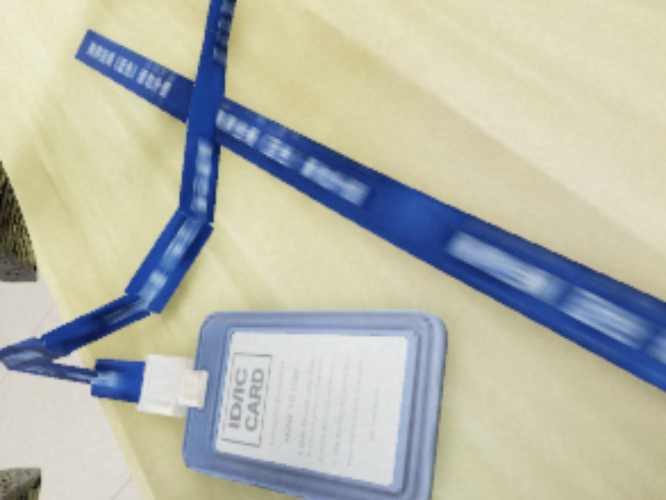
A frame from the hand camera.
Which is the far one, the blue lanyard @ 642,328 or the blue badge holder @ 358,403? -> The blue badge holder
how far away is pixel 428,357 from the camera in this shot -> 207 millimetres
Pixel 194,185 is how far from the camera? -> 283 millimetres
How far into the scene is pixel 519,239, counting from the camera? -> 206 millimetres
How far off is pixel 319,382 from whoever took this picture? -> 225 millimetres
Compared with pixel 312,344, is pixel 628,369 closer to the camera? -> Yes
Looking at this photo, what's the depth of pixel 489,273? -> 207 millimetres
